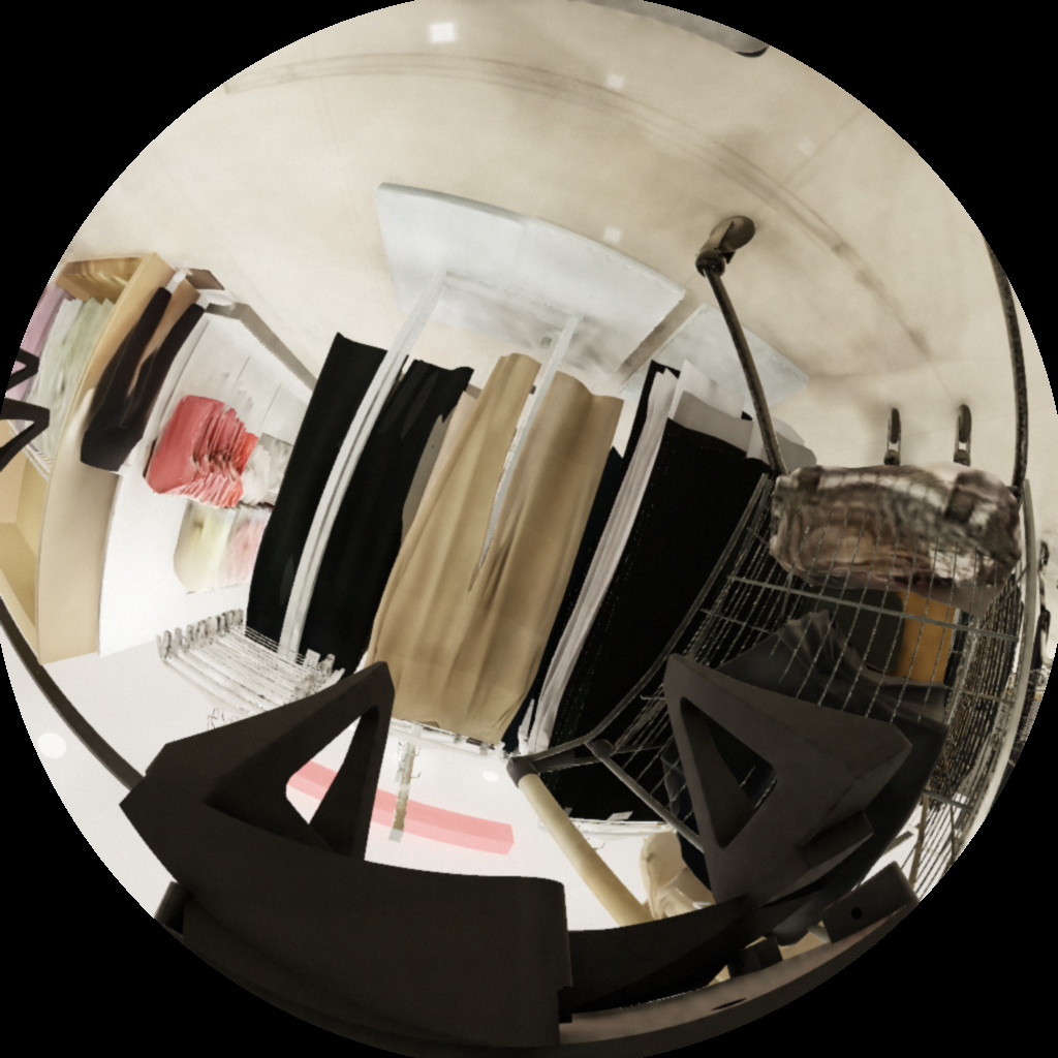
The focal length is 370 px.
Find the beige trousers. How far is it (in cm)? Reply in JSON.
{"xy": [430, 643], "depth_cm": 72.8}
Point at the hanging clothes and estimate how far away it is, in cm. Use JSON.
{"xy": [355, 559], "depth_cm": 90.1}
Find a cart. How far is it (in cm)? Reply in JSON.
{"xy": [770, 483], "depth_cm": 50.3}
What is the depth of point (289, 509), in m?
0.864
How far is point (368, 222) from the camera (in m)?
0.742
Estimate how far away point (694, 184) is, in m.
0.412
